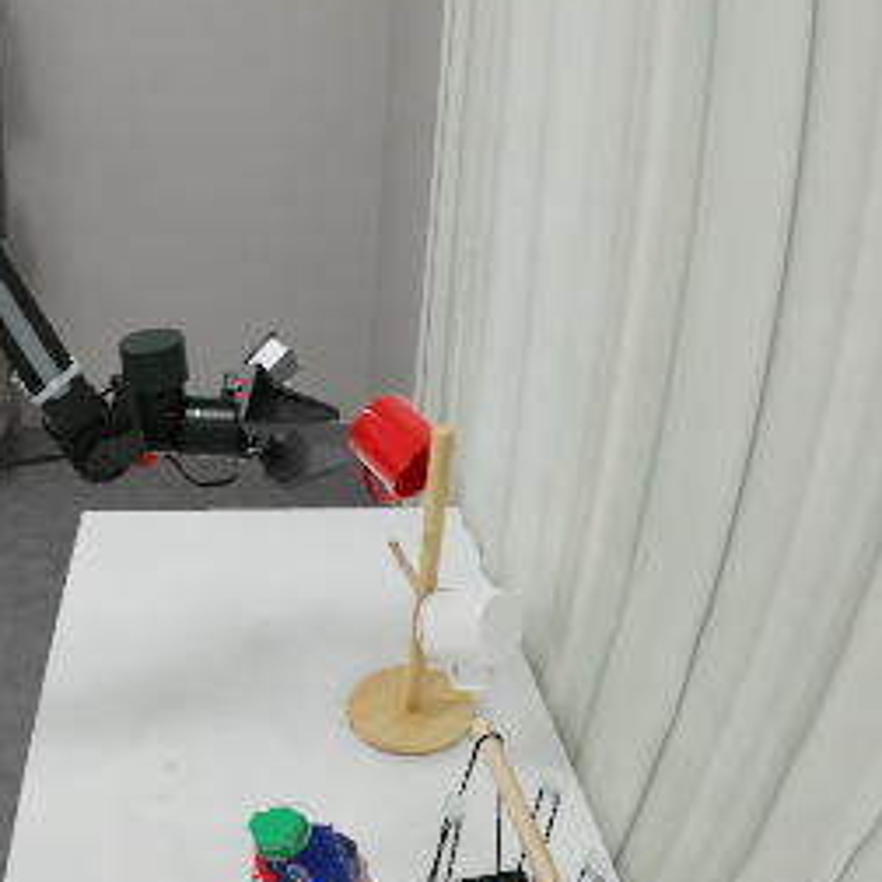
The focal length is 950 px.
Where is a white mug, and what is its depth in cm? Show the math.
Pixel: (491, 621)
Edges: (420, 638), (520, 638)
Size in the image = 520 - 420 = 100 px
Real size ≈ 8.8 cm
Distance = focal length * real size / size in the image = 950 * 8.8 / 100 = 83.6 cm
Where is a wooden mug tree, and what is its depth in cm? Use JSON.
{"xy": [411, 722], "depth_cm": 90.0}
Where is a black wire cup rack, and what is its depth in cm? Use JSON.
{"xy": [600, 869], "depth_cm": 55.0}
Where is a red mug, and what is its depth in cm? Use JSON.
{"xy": [379, 439], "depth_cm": 81.3}
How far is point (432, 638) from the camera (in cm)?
81.9
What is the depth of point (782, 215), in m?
0.513
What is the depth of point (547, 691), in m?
0.951
